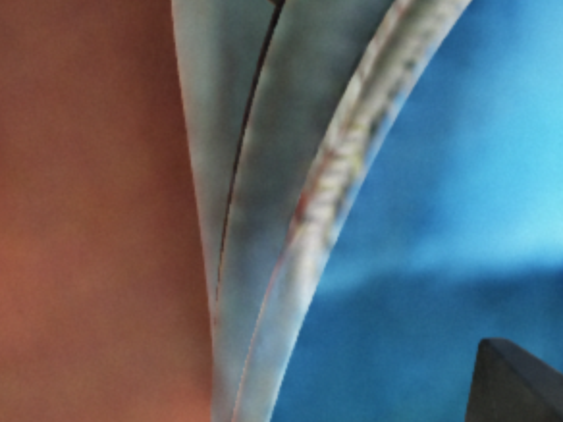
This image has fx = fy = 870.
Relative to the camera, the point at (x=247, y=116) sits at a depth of 7 cm.
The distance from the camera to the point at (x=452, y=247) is 17 cm.
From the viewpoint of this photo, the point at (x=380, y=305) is 18 cm away.
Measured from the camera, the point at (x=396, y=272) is 17 cm away.
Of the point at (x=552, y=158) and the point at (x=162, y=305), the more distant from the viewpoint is the point at (x=162, y=305).
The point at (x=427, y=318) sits 18 cm from the camera.
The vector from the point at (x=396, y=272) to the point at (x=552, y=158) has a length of 4 cm.
